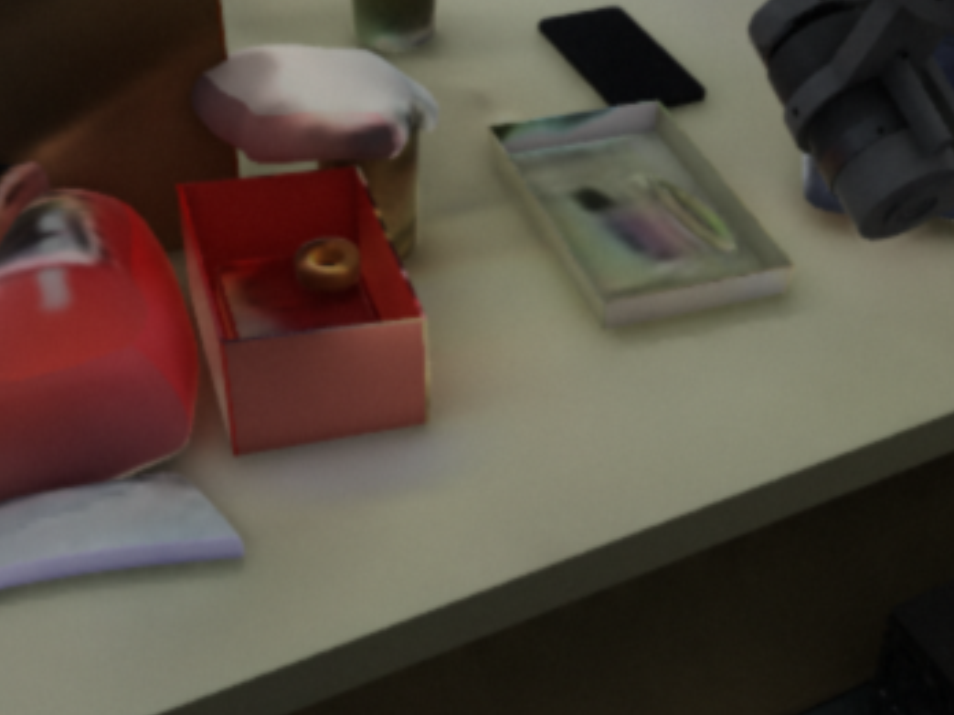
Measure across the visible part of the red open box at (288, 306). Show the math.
Actual size ≈ 13.6 cm
Endpoints: (197, 322), (411, 285)
Size in the image = sqrt((411 - 197)^2 + (322 - 285)^2) = 217 px
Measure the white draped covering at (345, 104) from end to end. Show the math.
Actual size ≈ 15.8 cm
Endpoints: (192, 104), (435, 104)
Size in the image = 435 - 192 = 243 px
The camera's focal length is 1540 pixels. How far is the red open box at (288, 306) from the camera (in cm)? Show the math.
Distance = focal length * actual size / size in the image = 1540 * 13.6 / 217 = 96.5 cm
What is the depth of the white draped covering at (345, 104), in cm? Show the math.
Distance = focal length * actual size / size in the image = 1540 * 15.8 / 243 = 100.1 cm
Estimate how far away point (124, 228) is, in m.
0.940
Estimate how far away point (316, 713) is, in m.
1.405
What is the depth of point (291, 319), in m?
0.939
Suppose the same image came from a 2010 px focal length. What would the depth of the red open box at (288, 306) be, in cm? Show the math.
Distance = focal length * actual size / size in the image = 2010 * 13.6 / 217 = 126.0 cm
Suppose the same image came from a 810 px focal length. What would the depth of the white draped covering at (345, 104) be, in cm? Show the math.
Distance = focal length * actual size / size in the image = 810 * 15.8 / 243 = 52.7 cm
